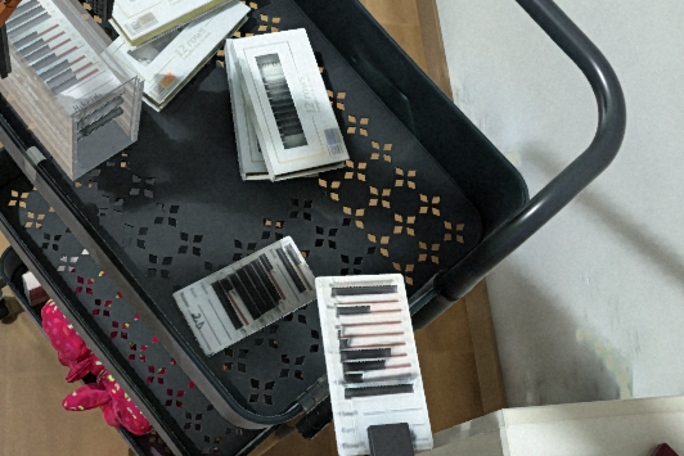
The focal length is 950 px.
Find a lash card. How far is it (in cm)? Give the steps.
Location: (391, 369)
Edge pixels: (326, 369), (417, 357)
Span in the image = √((417 − 326)² + (369 − 357)²) = 92 px
Physical span ≈ 5.2 cm
Depth = focal length × physical span / span in the image = 950 × 5.2 / 92 = 53.7 cm
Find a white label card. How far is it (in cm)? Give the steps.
Location: (242, 306)
Edge pixels: (189, 326), (306, 263)
Span in the image = √((306 − 189)² + (326 − 263)²) = 133 px
Physical span ≈ 9.8 cm
Depth = focal length × physical span / span in the image = 950 × 9.8 / 133 = 70.0 cm
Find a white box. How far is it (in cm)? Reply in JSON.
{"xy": [244, 131], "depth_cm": 72.2}
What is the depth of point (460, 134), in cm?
72.3
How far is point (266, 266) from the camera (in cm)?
69.3
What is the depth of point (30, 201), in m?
0.961
